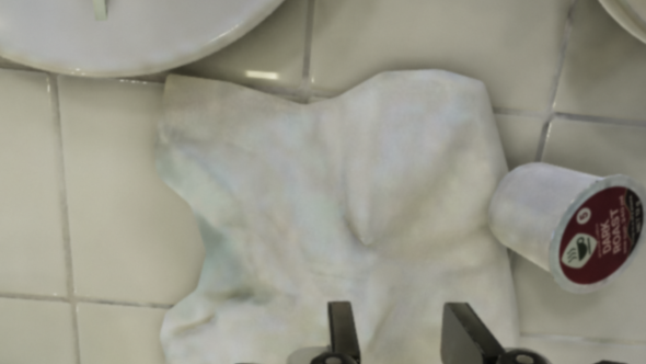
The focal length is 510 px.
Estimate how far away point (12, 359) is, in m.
0.27
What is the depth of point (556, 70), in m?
0.23
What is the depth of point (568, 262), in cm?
19.7
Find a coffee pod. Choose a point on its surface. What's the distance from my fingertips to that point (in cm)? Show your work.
Where the fingertips would meet: at (394, 328), depth ≈ 16.9 cm
Coffee pod: at (557, 207), depth ≈ 19.3 cm
Ahead = object depth − fingertip depth = 19.3 − 16.9 = 2.4 cm
Right of the fingertips ≈ 6.6 cm
Down from the fingertips ≈ -4.2 cm
Straight-line distance = √(ahead² + right² + down²) = √(2.4² + 6.6² + (-4.2)²) = 8.2 cm
